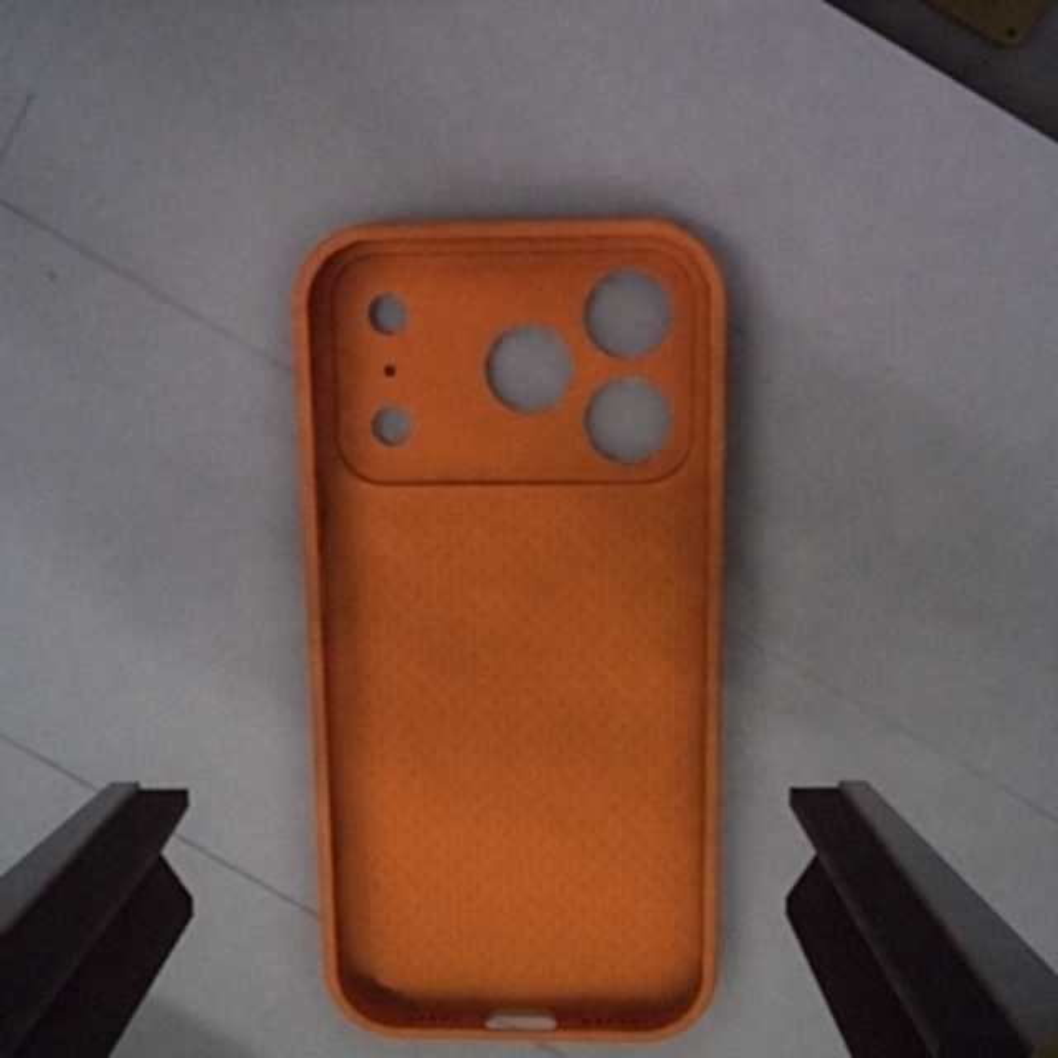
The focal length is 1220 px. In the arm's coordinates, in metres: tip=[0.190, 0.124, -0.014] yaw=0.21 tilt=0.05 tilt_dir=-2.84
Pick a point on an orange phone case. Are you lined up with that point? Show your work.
Orange phone case: pixel (509, 648)
Going straight down, the gripper lands at: (506, 744)
Offset right in the image ≈ 0.001 m
Offset up in the image ≈ 0.019 m
Image right, in the arm's axes = (cos(yaw), sin(yaw)) = (cos(0.21), sin(0.21)) = (0.978, 0.208)
Image up, in the arm's axes = (-sin(yaw), cos(yaw)) = (-0.208, 0.978)
Move = offset right * image right + offset up * image up = 0.001 * (0.978, 0.208) + 0.019 * (-0.208, 0.978) = (-0.003, 0.019) m
Target = tip + move = (0.190, 0.124) + (-0.003, 0.019) = (0.187, 0.143) m
Distance to move = sqrt((-0.003)^2 + 0.019^2) = 0.019 m
Lined up (within 0.02 m)? 0.019 < 0.02, so yes
